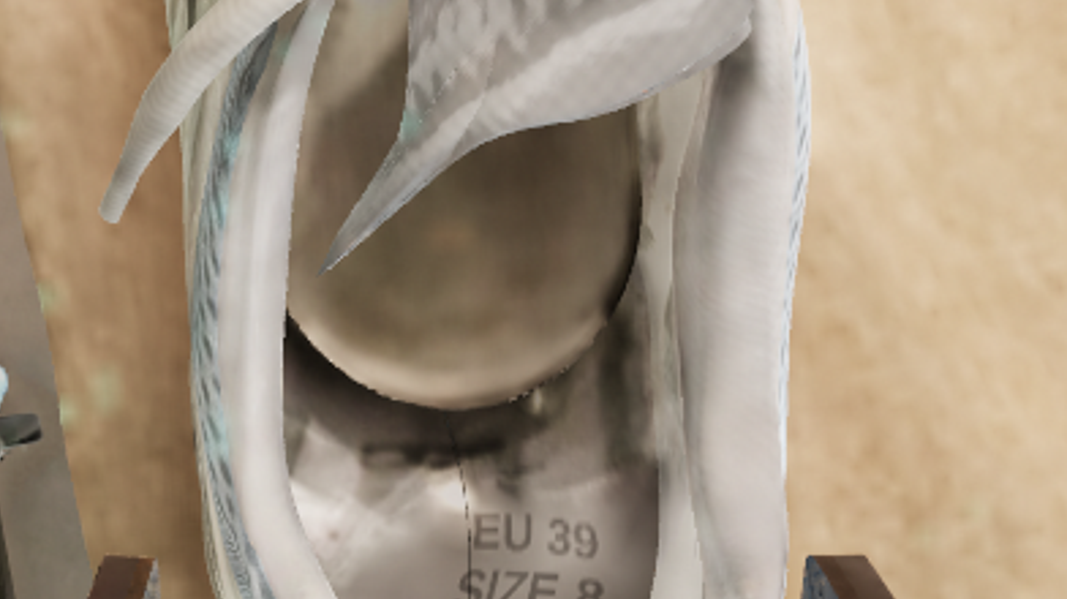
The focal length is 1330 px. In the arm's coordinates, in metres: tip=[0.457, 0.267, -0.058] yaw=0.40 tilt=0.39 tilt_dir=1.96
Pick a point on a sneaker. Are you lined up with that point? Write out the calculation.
Sneaker: at (455, 597)
Going straight down, the gripper lands at: (458, 544)
Error right in the image ≈ 0.000 m
Error up in the image ≈ -0.009 m
Image right, in the arm's axes = (cos(yaw), sin(yaw)) = (cos(0.40), sin(0.40)) = (0.921, 0.389)
Image up, in the arm's axes = (-sin(yaw), cos(yaw)) = (-0.389, 0.921)
Move = error right * image right + error up * image up = 0.000 * (0.921, 0.389) + (-0.009) * (-0.389, 0.921) = (0.004, -0.008) m
Target = tip + move = (0.457, 0.267) + (0.004, -0.008) = (0.461, 0.259) m
Length of the move = sqrt(0.004^2 + (-0.008)^2) = 0.009 m
Lined up (within 0.02 m)? 0.009 < 0.02, so yes
